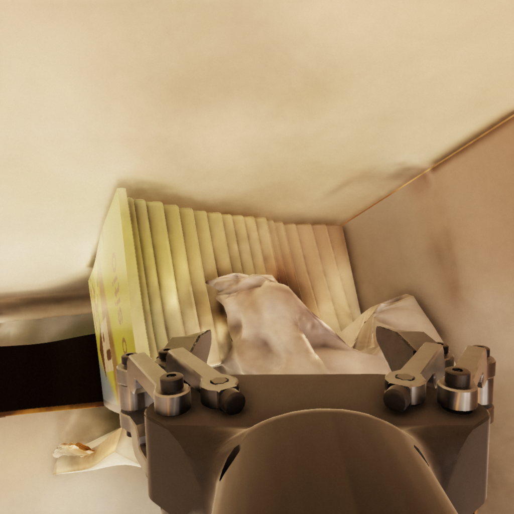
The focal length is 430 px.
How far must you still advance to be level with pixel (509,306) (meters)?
approx. 0.040 meters

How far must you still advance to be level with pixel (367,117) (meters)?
approx. 0.019 meters

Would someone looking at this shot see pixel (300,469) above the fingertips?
no

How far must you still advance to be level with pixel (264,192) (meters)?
approx. 0.092 meters

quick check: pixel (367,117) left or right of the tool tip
right

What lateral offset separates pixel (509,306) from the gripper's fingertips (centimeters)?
right 13.6 centimeters

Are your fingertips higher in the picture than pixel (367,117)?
no

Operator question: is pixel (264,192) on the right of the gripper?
no

